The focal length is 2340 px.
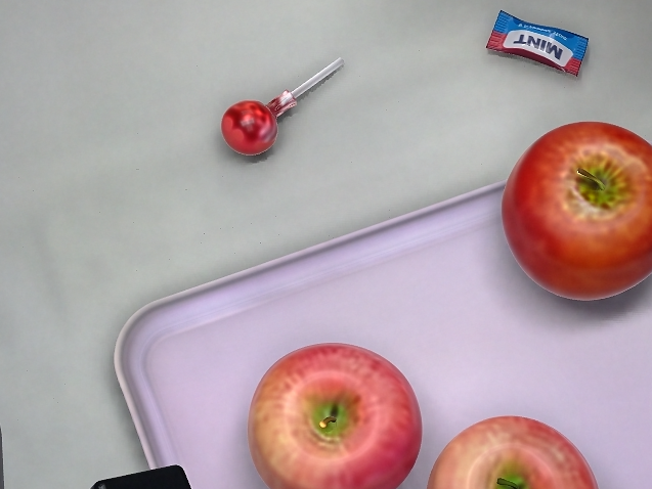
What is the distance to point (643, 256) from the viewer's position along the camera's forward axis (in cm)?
110.4

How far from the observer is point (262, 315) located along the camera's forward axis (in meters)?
1.158

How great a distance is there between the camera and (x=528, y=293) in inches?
45.64

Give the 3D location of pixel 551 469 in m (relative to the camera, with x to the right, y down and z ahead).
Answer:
(0.102, 0.101, 1.058)

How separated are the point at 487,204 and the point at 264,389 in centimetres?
16.4

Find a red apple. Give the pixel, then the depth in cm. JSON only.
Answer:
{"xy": [577, 239], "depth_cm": 109.8}

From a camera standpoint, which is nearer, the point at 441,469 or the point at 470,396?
the point at 441,469

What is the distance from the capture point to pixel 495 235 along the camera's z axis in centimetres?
117.0

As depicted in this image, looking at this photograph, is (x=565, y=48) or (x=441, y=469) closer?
(x=441, y=469)

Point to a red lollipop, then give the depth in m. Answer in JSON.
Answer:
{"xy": [254, 132], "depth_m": 1.169}

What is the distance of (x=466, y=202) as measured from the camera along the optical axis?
3.826ft

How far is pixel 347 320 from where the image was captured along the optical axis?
3.792ft

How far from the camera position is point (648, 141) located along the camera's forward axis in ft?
3.846

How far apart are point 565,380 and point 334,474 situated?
0.467ft

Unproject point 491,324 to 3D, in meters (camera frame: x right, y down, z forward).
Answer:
(0.082, 0.040, 1.154)

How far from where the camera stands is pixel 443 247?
3.834 feet

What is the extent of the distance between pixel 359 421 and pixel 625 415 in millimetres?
144

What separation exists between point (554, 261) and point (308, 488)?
0.522 ft

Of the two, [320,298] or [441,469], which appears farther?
[320,298]
